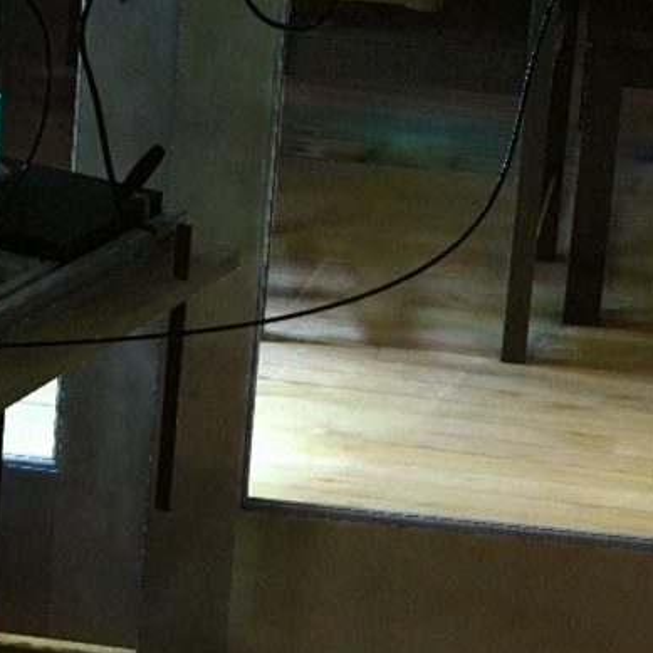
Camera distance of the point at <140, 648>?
5.40 m, roughly.
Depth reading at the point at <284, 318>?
I'd estimate 4.30 m.
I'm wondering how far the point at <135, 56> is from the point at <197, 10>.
I get 0.11 m.
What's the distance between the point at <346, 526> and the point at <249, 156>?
About 0.44 m.
